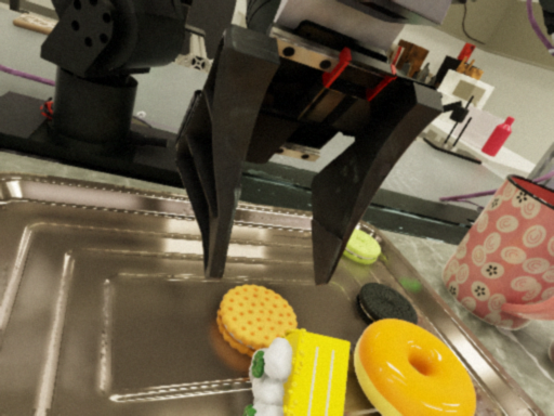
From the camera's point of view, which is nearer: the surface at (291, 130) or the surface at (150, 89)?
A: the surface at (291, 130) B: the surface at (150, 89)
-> A: the surface at (291, 130)
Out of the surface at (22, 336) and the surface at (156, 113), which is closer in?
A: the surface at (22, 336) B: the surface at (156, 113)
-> A: the surface at (22, 336)
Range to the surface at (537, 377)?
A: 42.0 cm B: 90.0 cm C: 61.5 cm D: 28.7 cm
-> D: 28.7 cm
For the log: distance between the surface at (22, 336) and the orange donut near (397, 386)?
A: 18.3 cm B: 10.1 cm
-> A: 18.3 cm
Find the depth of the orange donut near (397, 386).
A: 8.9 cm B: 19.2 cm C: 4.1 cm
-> B: 19.2 cm
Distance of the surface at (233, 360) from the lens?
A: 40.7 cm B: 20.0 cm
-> B: 20.0 cm
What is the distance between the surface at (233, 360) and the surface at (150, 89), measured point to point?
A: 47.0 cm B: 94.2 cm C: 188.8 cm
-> A: 47.0 cm
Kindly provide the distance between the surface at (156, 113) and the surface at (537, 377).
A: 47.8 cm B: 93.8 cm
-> A: 47.8 cm
